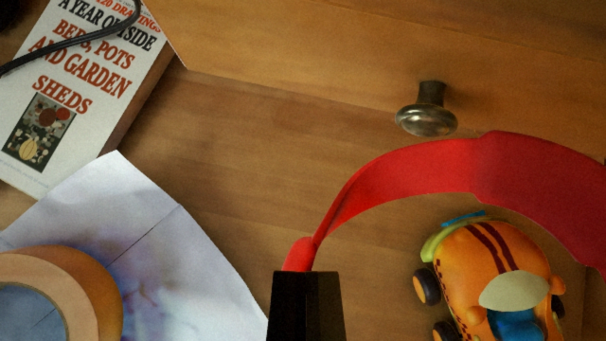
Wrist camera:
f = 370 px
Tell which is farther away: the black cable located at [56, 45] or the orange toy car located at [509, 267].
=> The black cable is further away.
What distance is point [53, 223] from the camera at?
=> It's roughly 28.5 cm from the lens.
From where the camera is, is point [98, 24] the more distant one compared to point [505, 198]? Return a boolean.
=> True
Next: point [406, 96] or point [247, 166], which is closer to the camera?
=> Point [406, 96] is the nearer one.
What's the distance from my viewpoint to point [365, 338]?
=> It's 30.1 cm away.
